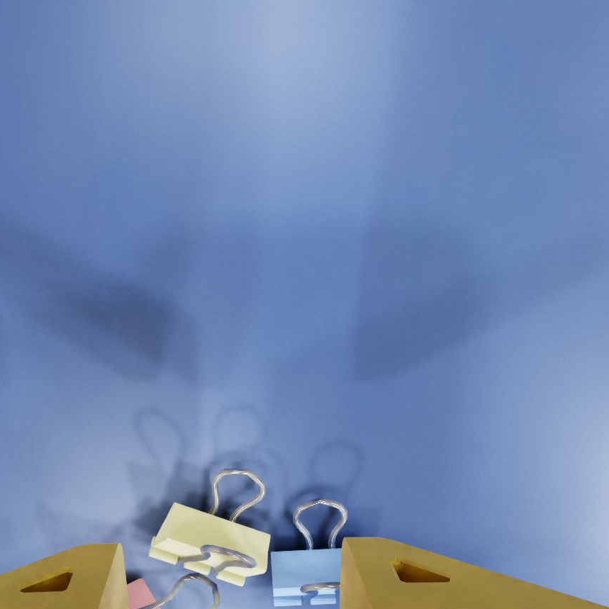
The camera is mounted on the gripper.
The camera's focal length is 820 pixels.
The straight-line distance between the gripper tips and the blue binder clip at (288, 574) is 2.3 centimeters.
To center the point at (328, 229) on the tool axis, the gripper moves 1.1 centimeters right and 3.4 centimeters up.
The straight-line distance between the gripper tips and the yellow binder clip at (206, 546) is 0.9 centimeters.
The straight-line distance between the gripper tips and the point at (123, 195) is 4.5 centimeters.
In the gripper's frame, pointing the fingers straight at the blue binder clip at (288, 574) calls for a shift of 0.8 centimeters right and 1.5 centimeters down.
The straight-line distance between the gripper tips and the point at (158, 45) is 5.8 centimeters.
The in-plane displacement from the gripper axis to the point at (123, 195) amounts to 1.3 centimeters left and 3.8 centimeters up.
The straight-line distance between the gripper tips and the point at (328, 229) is 4.1 centimeters.
